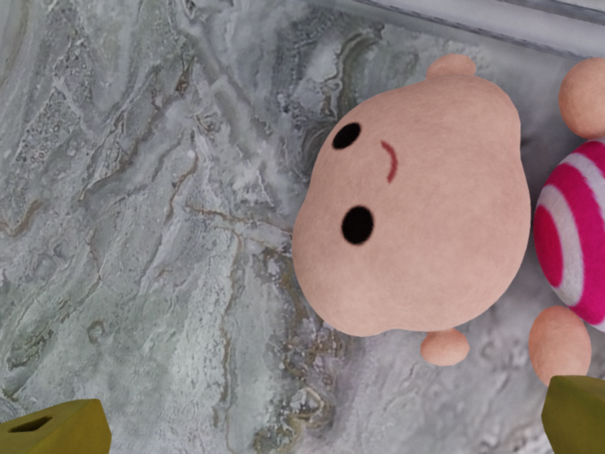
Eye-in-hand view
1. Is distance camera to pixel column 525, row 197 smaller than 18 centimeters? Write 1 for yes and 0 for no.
1
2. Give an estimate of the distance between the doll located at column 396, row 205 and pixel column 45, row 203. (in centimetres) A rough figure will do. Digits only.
24
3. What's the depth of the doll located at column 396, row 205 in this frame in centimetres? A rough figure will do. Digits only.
13
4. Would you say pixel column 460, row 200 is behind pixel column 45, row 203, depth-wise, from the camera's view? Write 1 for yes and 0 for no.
0
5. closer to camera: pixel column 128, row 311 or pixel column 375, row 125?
pixel column 375, row 125
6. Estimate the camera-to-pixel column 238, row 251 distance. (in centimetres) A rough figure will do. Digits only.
24
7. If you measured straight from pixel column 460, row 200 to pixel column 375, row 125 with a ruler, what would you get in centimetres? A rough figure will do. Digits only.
4
